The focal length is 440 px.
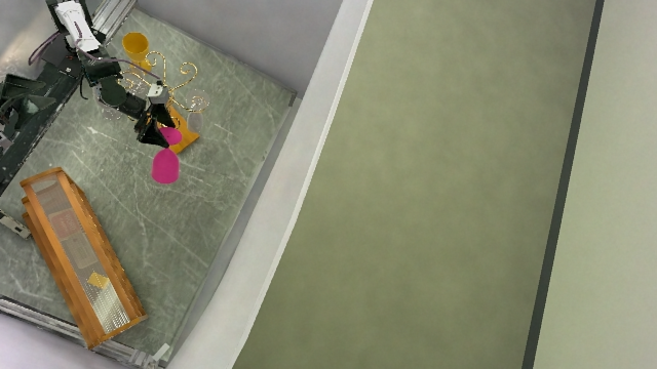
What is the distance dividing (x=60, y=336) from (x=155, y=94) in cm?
88.8

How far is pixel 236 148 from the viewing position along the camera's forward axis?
1.684 metres

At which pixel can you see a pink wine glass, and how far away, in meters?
(170,167), 1.316 meters

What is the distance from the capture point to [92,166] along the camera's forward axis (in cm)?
152.0

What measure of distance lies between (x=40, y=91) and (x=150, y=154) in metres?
0.421

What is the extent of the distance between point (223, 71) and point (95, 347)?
1087 millimetres

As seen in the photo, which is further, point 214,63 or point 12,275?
point 214,63

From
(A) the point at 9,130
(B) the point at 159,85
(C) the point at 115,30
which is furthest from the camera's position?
(C) the point at 115,30

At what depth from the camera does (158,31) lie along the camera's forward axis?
170.6 cm

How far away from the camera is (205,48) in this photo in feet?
5.726

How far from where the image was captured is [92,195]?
1.499m

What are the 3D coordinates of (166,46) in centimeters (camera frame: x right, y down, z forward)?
(-62.7, -53.5, 170.1)

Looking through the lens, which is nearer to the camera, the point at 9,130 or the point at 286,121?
the point at 9,130

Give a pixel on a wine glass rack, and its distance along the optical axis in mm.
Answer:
(186, 140), 1617 mm

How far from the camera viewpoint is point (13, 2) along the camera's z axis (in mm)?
1572

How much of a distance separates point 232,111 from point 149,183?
1.368 ft

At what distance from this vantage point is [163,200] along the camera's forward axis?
156.1cm

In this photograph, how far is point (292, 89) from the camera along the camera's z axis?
1812 mm

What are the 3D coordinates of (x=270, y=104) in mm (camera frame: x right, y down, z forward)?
(-234, -325, 1768)

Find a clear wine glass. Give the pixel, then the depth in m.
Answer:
[197, 100], 1.348 m

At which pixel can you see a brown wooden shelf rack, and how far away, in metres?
(72, 258), 1.183 metres
